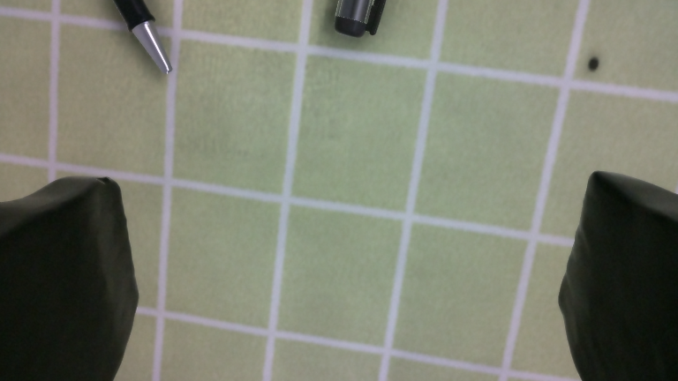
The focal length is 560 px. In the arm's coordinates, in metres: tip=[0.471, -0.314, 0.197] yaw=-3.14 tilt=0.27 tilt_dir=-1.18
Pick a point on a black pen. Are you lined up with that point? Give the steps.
Black pen: at (138, 21)
Spot straight below the gripper: (376, 140)
Offset right in the image ≈ -0.070 m
Offset up in the image ≈ 0.035 m
Image right, in the arm's axes = (cos(yaw), sin(yaw)) = (cos(-3.14), sin(-3.14)) = (-1.000, -0.002)
Image up, in the arm's axes = (-sin(yaw), cos(yaw)) = (0.002, -1.000)
Move = offset right · image right + offset up · image up = -0.070 · (-1.000, -0.002) + 0.035 · (0.002, -1.000) = (0.070, -0.035) m
Target = tip + move = (0.471, -0.314) + (0.070, -0.035) = (0.541, -0.349) m
Length of the move = √(0.070² + (-0.035)²) = 0.078 m
Lined up (within 0.02 m)? 0.078 ≥ 0.02, so no
